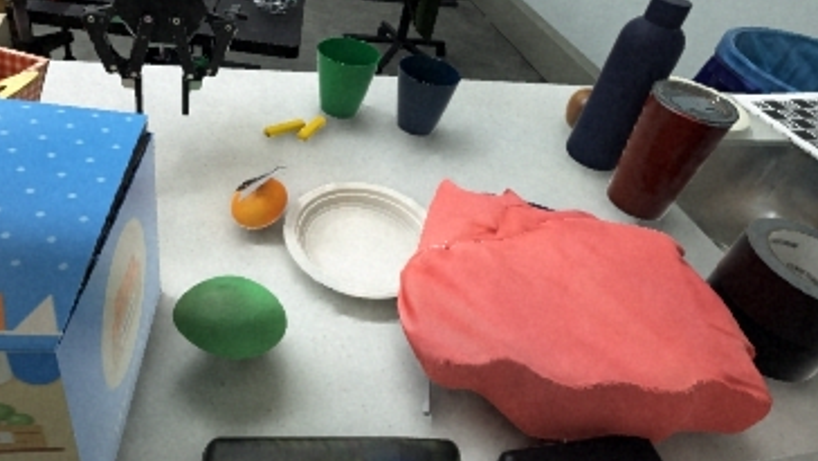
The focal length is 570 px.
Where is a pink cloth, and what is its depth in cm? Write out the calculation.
Location: (473, 288)
Endpoints: (400, 288), (752, 359)
Span in pixels = sqrt((752 - 400)^2 + (359 - 288)^2) = 359 px
Actual span: about 28.6 cm
Distance = focal length * actual span / span in pixels = 570 * 28.6 / 359 = 45.4 cm
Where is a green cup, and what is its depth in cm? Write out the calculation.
Location: (340, 79)
Endpoints: (348, 38), (348, 118)
Span in pixels = 118 - 38 = 80 px
Actual span: about 10.5 cm
Distance = focal length * actual span / span in pixels = 570 * 10.5 / 80 = 74.8 cm
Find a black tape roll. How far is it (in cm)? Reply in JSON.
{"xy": [814, 311], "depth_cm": 45.6}
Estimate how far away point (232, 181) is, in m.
0.601
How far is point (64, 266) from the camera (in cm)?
26.2
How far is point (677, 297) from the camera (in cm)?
49.9
